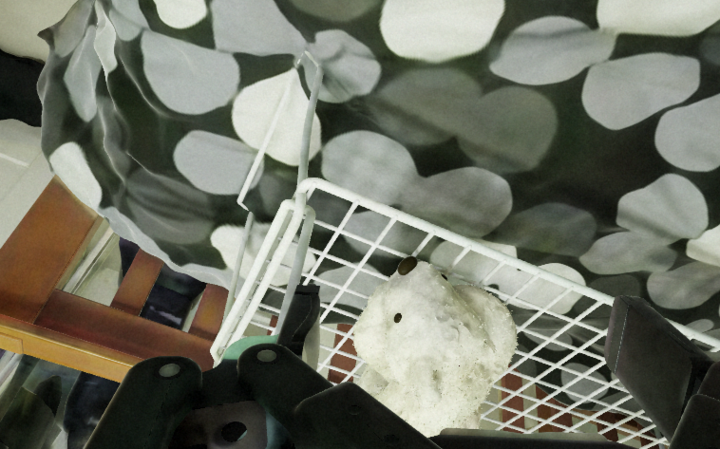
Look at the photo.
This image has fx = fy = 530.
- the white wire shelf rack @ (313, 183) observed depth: 31.9 centimeters
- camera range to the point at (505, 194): 48.7 centimeters
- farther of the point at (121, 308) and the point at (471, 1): the point at (121, 308)
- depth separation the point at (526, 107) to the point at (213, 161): 12.2 centimeters
